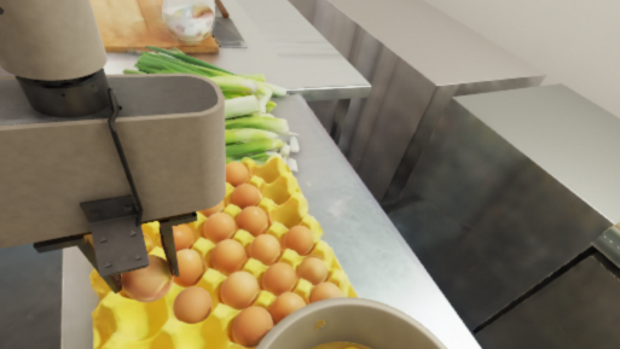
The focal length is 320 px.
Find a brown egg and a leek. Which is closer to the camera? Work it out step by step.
Brown egg: at (270, 255), depth ≈ 41.7 cm
Leek: at (264, 143), depth ≈ 57.9 cm
Depths: 41.7 < 57.9
Answer: brown egg
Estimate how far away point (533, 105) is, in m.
1.10
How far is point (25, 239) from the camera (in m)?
0.19
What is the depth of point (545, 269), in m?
0.90
